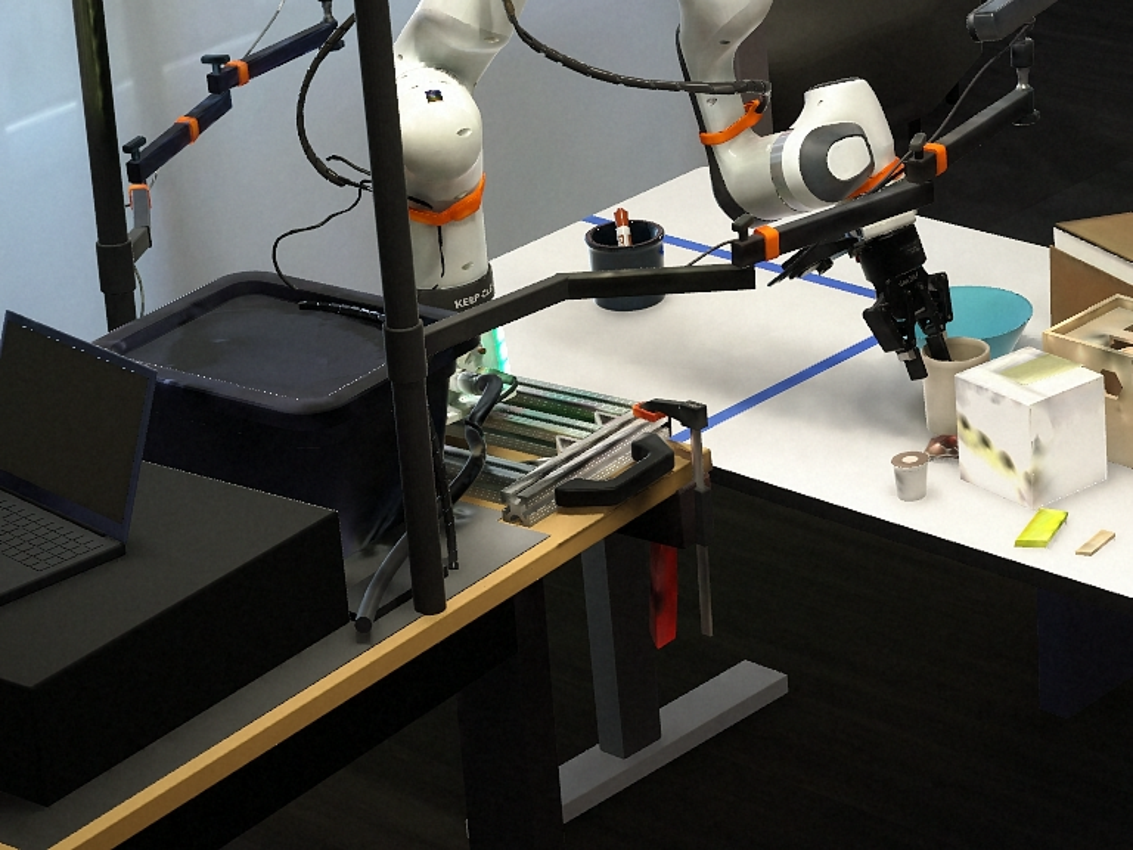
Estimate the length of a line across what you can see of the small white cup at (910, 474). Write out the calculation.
True span ≈ 5.7 cm
Edge pixels: (910, 451), (910, 501)
Span in the image = 501 − 451 = 50 px
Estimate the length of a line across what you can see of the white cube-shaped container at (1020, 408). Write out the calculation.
True span ≈ 16.6 cm
Edge pixels: (957, 432), (1104, 424)
Span in the image = √((1104 − 957)² + (432 − 424)²) = 147 px
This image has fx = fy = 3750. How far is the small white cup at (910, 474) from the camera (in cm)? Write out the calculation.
Depth = focal length × true span / span in the image = 3750 × 5.7 / 50 = 427.5 cm
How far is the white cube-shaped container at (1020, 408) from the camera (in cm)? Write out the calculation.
Depth = focal length × true span / span in the image = 3750 × 16.6 / 147 = 423.5 cm
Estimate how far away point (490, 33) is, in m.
4.208
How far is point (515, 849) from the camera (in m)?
4.658
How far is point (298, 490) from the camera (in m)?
4.043
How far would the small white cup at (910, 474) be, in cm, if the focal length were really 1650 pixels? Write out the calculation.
Depth = focal length × true span / span in the image = 1650 × 5.7 / 50 = 188.1 cm
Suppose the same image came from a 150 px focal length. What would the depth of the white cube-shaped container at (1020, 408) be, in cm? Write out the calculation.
Depth = focal length × true span / span in the image = 150 × 16.6 / 147 = 16.9 cm
